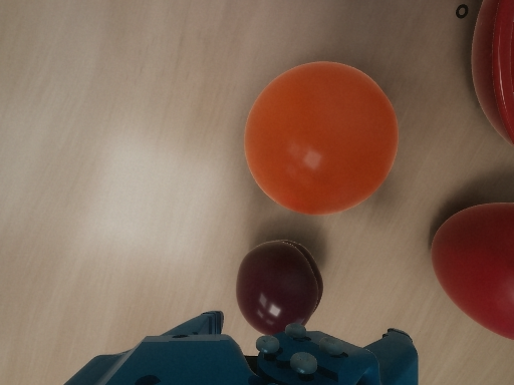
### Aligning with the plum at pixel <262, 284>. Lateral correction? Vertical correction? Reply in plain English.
1 cm to the right and 1 cm up to line up with the plum at pixel <262, 284>.

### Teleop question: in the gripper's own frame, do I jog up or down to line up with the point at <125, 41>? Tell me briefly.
You'd move up.

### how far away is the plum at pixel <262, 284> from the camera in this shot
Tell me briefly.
It's about 15 cm away.

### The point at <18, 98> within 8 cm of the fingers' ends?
nope

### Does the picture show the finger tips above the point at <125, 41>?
Nope.

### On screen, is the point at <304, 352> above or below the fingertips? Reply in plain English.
In the camera image, the point at <304, 352> is below the fingertips.

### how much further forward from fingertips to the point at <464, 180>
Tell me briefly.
5 cm more.

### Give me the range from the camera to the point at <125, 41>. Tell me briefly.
16 cm or so.

